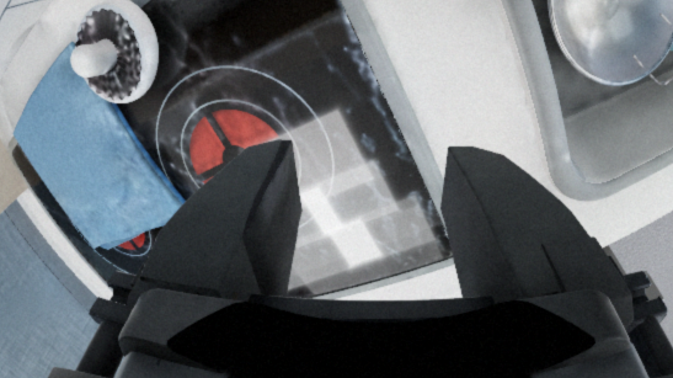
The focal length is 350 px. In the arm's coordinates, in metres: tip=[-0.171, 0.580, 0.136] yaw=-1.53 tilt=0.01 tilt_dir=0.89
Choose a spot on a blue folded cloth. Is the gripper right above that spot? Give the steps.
Blue folded cloth: at (76, 150)
Going straight down, the gripper lands at: (376, 99)
Error right in the picture: about -0.168 m
Error up in the picture: about -0.022 m
Picture right, in the arm's axes = (cos(yaw), sin(yaw)) = (cos(-1.53), sin(-1.53)) = (0.041, -0.999)
Picture up, in the arm's axes = (-sin(yaw), cos(yaw)) = (0.999, 0.041)
Move = error right * picture right + error up * picture up = -0.168 * (0.041, -0.999) + (-0.022) * (0.999, 0.041) = (-0.029, 0.167) m
New position = tip + move = (-0.171, 0.580) + (-0.029, 0.167) = (-0.200, 0.747) m
Length of the move = sqrt((-0.029)^2 + 0.167^2) = 0.169 m
Lined up (within 0.02 m)? 0.169 >= 0.02, so no
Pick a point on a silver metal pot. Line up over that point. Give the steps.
Silver metal pot: at (624, 26)
Going straight down, the gripper lands at: (376, 99)
Error right in the picture: about 0.158 m
Error up in the picture: about 0.035 m
Picture right, in the arm's axes = (cos(yaw), sin(yaw)) = (cos(-1.53), sin(-1.53)) = (0.041, -0.999)
Picture up, in the arm's axes = (-sin(yaw), cos(yaw)) = (0.999, 0.041)
Move = error right * picture right + error up * picture up = 0.158 * (0.041, -0.999) + 0.035 * (0.999, 0.041) = (0.041, -0.156) m
New position = tip + move = (-0.171, 0.580) + (0.041, -0.156) = (-0.130, 0.424) m
Length of the move = sqrt(0.041^2 + (-0.156)^2) = 0.161 m
Lined up before moving (within 0.02 m)? 0.161 >= 0.02, so no
